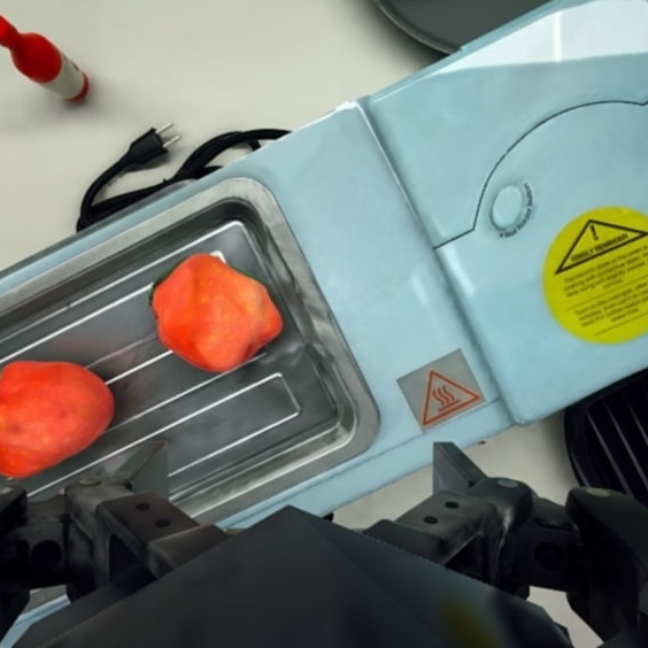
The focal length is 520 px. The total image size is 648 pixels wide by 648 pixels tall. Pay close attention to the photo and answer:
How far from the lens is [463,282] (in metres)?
0.251

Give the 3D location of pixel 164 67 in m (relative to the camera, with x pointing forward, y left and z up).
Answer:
(0.441, 0.136, 0.220)

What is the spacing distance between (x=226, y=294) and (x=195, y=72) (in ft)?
0.995

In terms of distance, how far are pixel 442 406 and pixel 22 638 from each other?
21.4 centimetres

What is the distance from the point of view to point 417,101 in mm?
242

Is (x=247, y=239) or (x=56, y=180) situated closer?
(x=247, y=239)

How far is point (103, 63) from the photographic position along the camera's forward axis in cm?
44.1

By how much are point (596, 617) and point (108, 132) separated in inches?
18.57

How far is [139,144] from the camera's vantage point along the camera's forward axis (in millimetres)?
432

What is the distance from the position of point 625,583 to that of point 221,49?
0.464m

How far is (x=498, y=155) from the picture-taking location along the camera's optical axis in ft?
0.803

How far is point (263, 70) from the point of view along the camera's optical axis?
1.448ft

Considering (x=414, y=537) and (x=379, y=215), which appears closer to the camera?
(x=414, y=537)

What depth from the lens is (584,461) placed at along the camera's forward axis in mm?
443

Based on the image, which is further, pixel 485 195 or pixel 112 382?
pixel 112 382

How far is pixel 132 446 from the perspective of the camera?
0.896 ft

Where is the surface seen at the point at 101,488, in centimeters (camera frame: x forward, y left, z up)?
(12.2, 5.2, -3.8)
